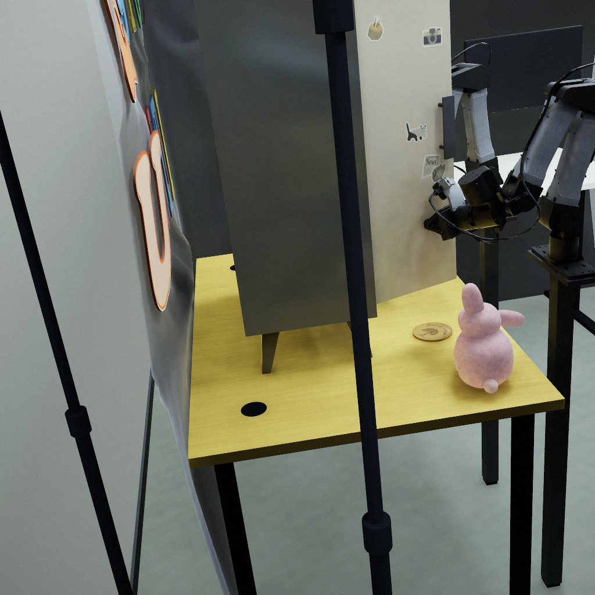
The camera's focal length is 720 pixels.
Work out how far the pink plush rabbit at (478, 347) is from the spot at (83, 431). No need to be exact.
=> ~0.8 meters
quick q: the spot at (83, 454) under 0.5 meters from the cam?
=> No
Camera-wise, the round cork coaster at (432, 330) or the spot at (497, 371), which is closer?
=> The spot at (497, 371)
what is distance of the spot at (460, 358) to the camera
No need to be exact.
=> ~1.6 meters
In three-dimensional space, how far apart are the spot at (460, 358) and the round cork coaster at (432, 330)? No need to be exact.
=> ~0.3 meters
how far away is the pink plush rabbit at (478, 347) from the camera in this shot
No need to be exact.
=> ~1.5 meters
